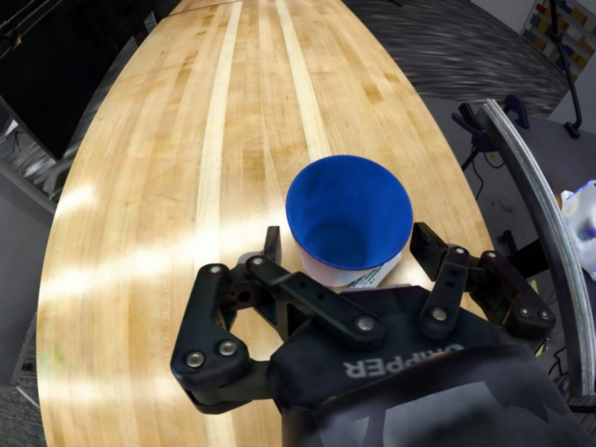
Operator: How wide is the blue cup near (332, 205) from the gripper's point of view? (in centimeters)
Robot: Somewhere near 8.8 centimetres.
Operator: i need the depth for the blue cup near (332, 205)
(in centimeters)
Robot: Maybe 22.4 centimetres.
